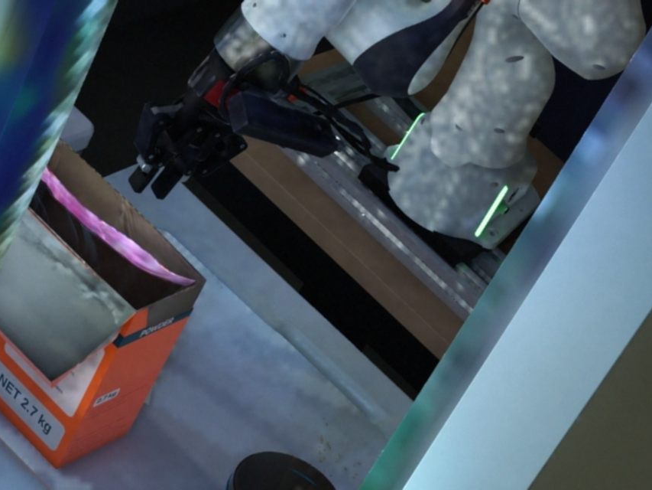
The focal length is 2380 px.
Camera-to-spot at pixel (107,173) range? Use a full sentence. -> Measured from the camera, the spot at pixel (107,173) is 419 cm away.
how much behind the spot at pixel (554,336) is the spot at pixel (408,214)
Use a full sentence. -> The spot at pixel (408,214) sits deeper in the scene than the spot at pixel (554,336), by 162 cm.
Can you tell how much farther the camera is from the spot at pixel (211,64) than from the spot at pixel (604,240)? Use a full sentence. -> Subtracting the depth of the spot at pixel (604,240) from that of the spot at pixel (211,64) gives 117 cm.
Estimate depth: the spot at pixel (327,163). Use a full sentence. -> The spot at pixel (327,163) lies at roughly 293 cm from the camera.
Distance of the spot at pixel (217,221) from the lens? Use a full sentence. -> Seen from the camera, the spot at pixel (217,221) lies at a depth of 266 cm.
